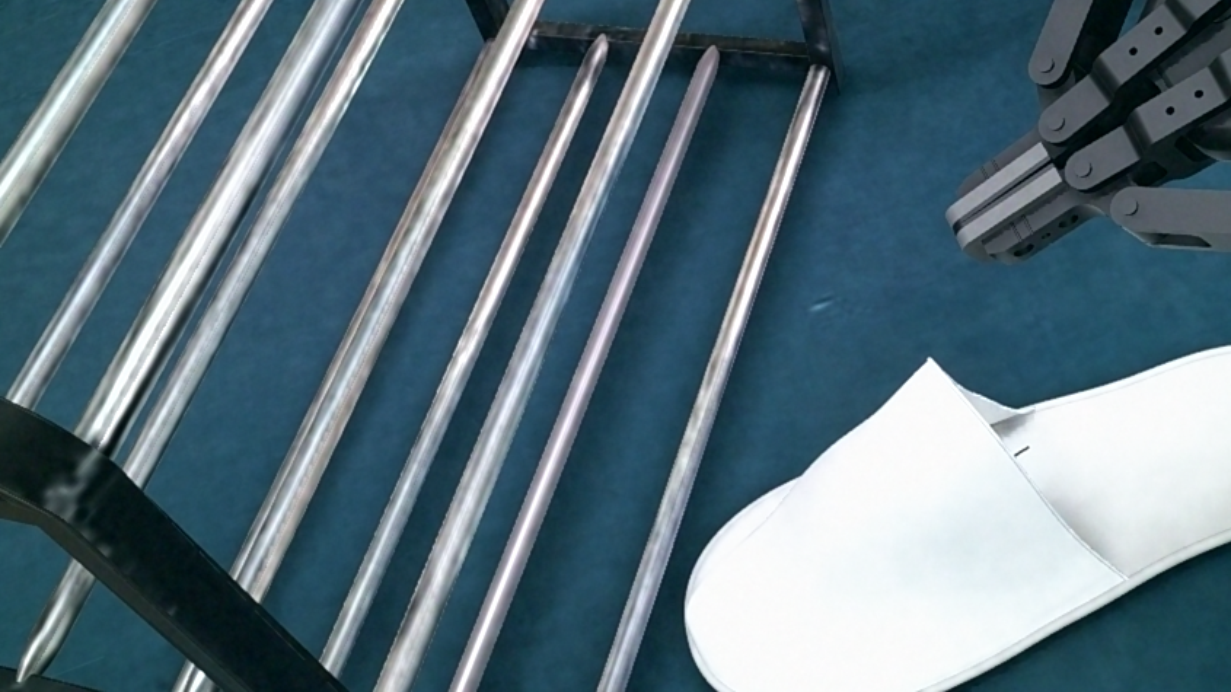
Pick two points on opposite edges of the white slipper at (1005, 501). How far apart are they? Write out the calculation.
Actual size ~ 11.6 cm
Endpoints: (934, 361), (1067, 624)
Apparent size = sqrt((1067 - 934)**2 + (624 - 361)**2) = 295 px
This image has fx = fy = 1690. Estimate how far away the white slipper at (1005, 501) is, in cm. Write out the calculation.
Distance from the camera = focal length * actual size / apparent size = 1690 * 11.6 / 295 = 66.5 cm
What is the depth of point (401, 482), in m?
0.710
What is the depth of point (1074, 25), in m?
0.501
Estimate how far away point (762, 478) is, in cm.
70.9
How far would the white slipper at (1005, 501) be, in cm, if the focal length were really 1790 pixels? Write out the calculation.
Distance from the camera = focal length * actual size / apparent size = 1790 * 11.6 / 295 = 70.4 cm
